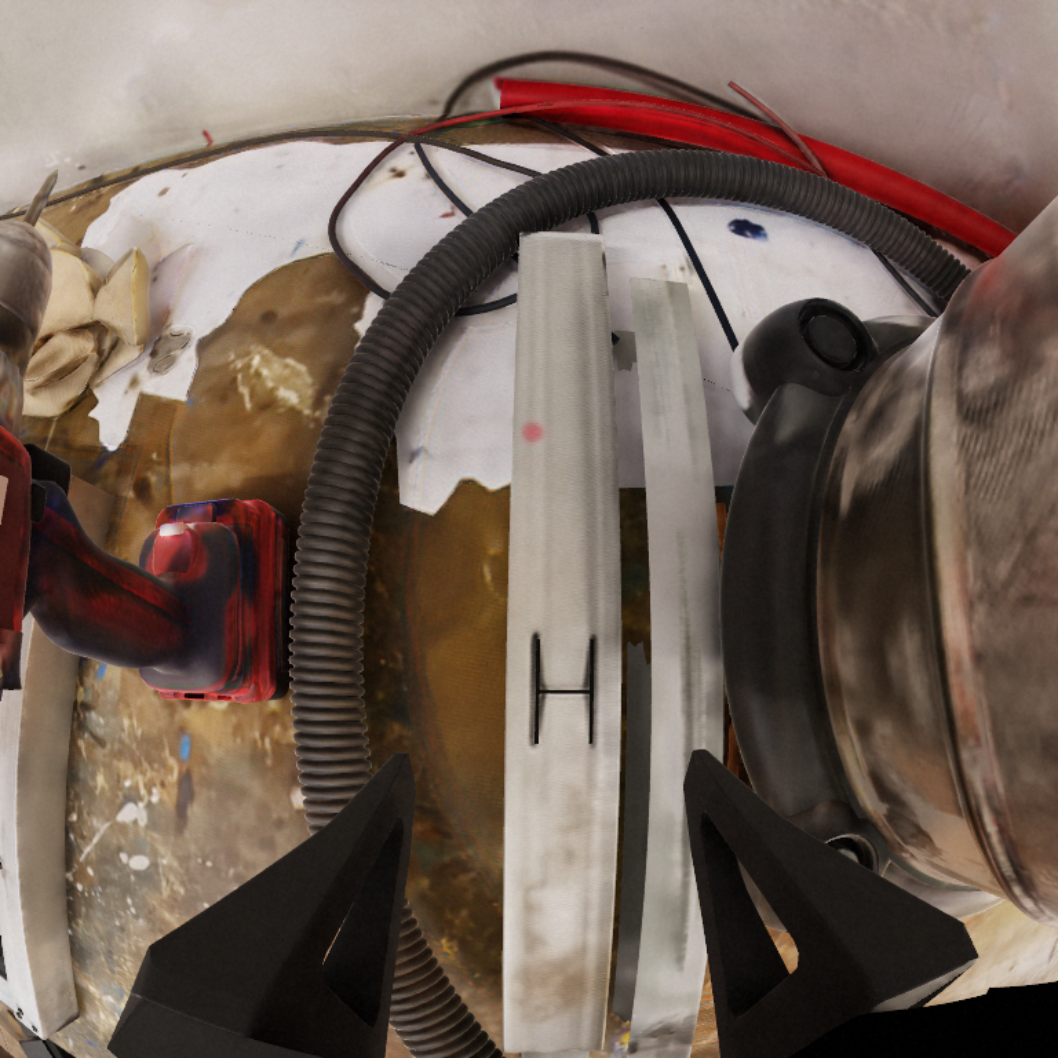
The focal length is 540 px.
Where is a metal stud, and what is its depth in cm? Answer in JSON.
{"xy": [559, 336], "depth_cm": 26.8}
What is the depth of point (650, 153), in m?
0.316
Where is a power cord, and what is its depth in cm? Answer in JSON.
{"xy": [367, 280], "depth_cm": 33.6}
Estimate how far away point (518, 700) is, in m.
0.223
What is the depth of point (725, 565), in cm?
22.8
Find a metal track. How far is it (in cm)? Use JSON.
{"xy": [682, 710], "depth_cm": 22.3}
